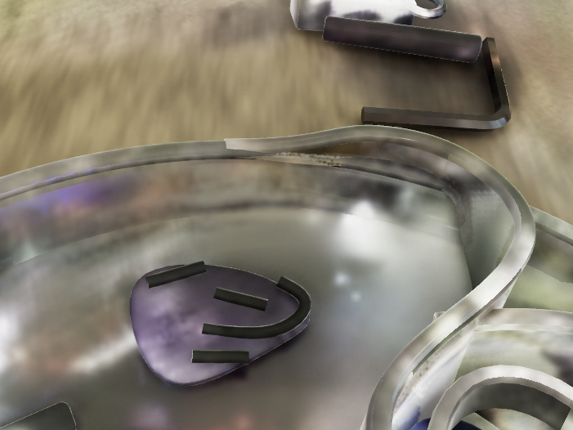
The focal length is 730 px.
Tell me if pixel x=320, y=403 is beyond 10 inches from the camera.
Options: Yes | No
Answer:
No
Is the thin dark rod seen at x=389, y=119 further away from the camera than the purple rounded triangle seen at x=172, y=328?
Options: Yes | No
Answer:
Yes
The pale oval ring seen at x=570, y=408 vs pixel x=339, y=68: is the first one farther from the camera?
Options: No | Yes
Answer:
No
